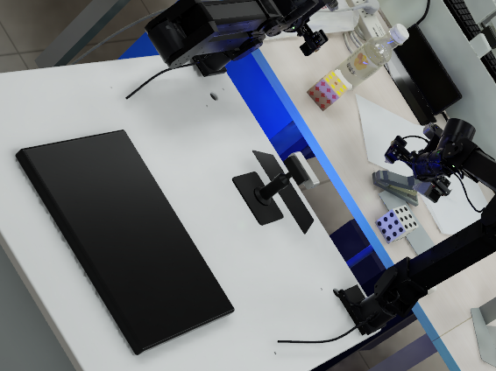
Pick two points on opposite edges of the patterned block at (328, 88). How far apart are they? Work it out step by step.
True size ~ 7.6 cm
Opposite edges: (314, 101), (340, 79)
Size in the image = sqrt((340 - 314)**2 + (101 - 79)**2) = 34 px
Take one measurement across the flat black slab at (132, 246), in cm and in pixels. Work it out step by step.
True size ~ 38.0 cm
Opposite edges: (68, 140), (186, 334)
Size in the image = sqrt((186 - 68)**2 + (334 - 140)**2) = 227 px
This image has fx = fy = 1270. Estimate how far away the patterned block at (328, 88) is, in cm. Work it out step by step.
Distance = focal length * true size / size in the image = 1270 * 7.6 / 34 = 283.9 cm
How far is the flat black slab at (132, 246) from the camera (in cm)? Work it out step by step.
Distance = focal length * true size / size in the image = 1270 * 38.0 / 227 = 212.6 cm
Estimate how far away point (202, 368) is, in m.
2.09
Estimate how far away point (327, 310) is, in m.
2.45
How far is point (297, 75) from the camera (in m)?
2.81
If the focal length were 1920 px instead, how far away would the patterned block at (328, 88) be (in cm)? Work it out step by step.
Distance = focal length * true size / size in the image = 1920 * 7.6 / 34 = 429.2 cm
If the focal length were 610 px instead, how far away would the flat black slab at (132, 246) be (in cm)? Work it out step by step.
Distance = focal length * true size / size in the image = 610 * 38.0 / 227 = 102.1 cm
